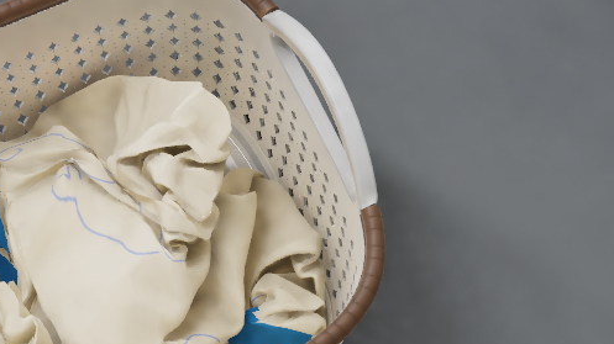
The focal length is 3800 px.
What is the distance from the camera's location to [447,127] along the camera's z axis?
80.33 inches

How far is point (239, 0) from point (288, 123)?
81 mm

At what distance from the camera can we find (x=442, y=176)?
203.1cm

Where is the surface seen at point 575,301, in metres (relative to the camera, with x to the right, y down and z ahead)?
(0.142, 0.069, 2.008)

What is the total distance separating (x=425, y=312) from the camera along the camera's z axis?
200.6cm

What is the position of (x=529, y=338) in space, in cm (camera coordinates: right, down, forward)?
(11.7, 8.8, 200.2)

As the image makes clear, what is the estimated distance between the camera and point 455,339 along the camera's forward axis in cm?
200.2

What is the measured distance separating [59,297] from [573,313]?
277mm

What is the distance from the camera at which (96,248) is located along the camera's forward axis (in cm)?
193.4

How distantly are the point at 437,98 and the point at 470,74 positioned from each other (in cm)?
2.2

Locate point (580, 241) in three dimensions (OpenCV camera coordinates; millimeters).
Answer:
(145, 37, 2019)

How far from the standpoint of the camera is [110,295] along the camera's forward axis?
1.918 m

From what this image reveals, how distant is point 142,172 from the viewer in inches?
76.67

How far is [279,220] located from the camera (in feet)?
6.543

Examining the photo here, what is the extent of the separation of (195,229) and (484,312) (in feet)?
0.595

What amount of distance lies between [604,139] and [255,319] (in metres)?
0.223

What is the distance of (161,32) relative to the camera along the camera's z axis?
197.0cm
